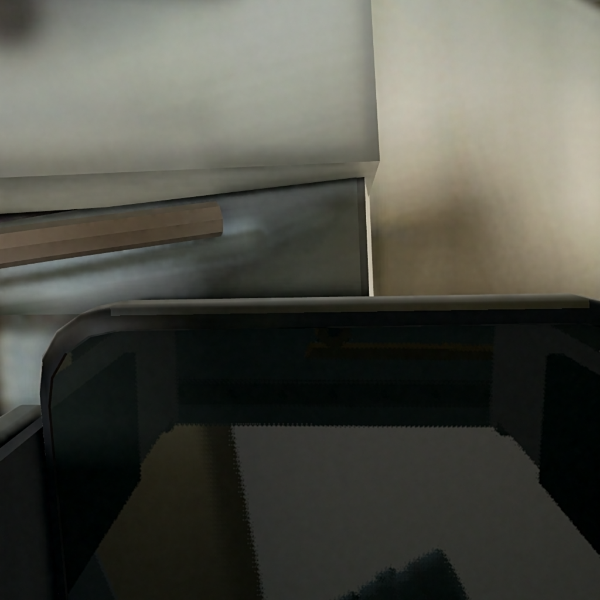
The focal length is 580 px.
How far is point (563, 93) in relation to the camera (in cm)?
14.7

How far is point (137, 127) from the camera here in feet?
0.207

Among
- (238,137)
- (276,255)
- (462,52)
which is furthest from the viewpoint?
(462,52)

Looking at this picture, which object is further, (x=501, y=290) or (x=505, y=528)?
(x=501, y=290)

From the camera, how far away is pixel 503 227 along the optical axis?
0.497 ft

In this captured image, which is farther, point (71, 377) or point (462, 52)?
point (462, 52)

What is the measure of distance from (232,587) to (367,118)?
6.6 cm

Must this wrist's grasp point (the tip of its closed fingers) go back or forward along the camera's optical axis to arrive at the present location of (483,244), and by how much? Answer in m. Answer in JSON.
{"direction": "forward", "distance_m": 0.065}

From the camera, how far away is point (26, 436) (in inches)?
2.96

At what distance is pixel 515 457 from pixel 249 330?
0.129 ft

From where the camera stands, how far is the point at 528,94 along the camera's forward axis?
0.147 m

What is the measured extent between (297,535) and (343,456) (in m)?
0.013

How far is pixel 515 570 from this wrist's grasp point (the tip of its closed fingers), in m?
0.024

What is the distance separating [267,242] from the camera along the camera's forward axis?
0.089 m

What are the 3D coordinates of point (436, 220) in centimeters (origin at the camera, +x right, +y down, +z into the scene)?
(3.6, -2.1, 15.1)

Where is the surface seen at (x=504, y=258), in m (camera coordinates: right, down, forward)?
(0.054, -0.011, 0.153)

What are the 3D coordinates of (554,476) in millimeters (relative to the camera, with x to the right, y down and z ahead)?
(34, 24, 78)

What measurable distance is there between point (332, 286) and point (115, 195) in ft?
0.113

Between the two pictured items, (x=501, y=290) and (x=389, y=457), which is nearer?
(x=389, y=457)

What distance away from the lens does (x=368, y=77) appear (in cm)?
7.4

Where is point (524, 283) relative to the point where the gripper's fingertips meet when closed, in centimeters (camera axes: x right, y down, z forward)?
(5.2, -3.5, 6.7)

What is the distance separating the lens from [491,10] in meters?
0.144

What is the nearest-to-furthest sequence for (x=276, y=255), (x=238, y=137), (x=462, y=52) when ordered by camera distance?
1. (x=238, y=137)
2. (x=276, y=255)
3. (x=462, y=52)

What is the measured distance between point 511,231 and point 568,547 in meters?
0.091

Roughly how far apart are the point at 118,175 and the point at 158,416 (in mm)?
32

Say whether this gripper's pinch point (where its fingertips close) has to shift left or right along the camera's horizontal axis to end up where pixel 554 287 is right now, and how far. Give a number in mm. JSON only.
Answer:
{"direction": "right", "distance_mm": 60}

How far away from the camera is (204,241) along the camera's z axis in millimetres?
89
